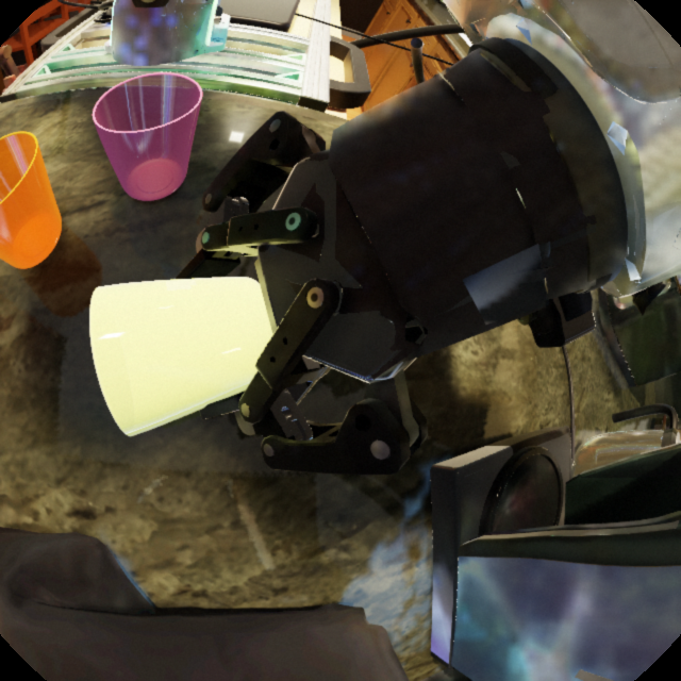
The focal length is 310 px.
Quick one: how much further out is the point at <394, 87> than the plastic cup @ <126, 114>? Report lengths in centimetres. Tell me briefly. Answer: 106.8 centimeters, approximately.
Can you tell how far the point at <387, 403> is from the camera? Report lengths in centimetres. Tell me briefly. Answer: 9.4 centimeters from the camera.
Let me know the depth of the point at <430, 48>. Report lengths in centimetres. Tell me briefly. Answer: Around 88.5 centimeters.
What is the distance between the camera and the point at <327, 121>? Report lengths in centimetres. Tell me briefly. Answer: Maybe 29.6 centimeters.
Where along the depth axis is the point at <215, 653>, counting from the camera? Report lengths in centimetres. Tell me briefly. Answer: About 9.8 centimeters.
